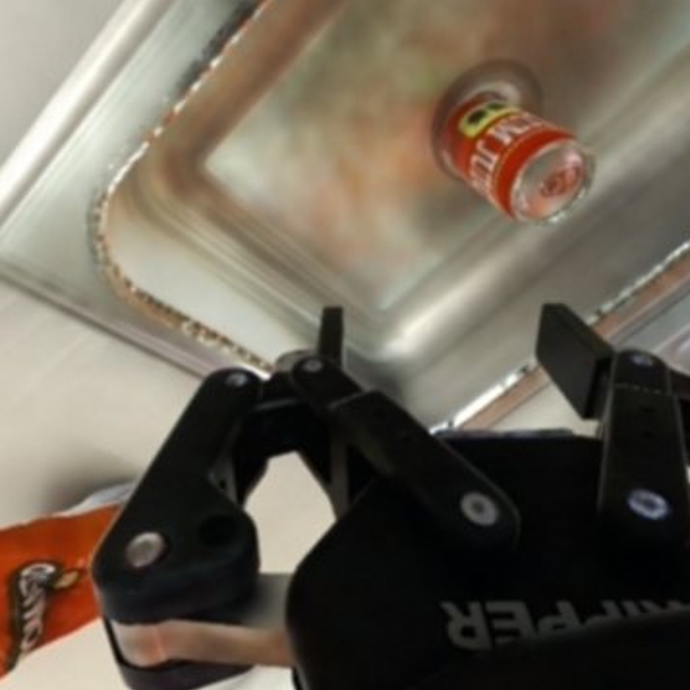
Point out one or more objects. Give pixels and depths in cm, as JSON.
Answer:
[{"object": "red can", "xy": [540, 190], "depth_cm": 27.1}, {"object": "orange chip bag", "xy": [41, 584], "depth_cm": 29.4}]

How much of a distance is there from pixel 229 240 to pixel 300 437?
25.0 centimetres

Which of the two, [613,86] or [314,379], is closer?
[314,379]

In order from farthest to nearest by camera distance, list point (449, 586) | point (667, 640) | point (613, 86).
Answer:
point (613, 86)
point (449, 586)
point (667, 640)

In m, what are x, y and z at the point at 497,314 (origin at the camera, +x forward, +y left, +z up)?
(0.406, -0.129, 0.033)

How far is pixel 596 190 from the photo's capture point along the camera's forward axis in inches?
15.08

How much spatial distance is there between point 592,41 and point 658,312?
20.6 cm

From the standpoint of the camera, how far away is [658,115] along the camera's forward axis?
0.362 m

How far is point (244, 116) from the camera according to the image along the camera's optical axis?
0.294 m

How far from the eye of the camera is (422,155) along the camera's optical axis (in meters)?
0.346

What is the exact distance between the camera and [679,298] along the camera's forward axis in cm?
35.9

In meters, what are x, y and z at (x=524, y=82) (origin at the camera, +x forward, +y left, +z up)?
(0.330, -0.130, 0.197)

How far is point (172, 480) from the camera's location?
0.278 feet

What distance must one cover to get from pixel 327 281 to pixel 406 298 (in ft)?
0.265

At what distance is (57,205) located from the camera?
199 mm

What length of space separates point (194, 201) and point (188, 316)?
10.1 cm

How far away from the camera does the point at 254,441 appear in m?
0.116

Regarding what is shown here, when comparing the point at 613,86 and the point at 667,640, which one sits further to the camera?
the point at 613,86
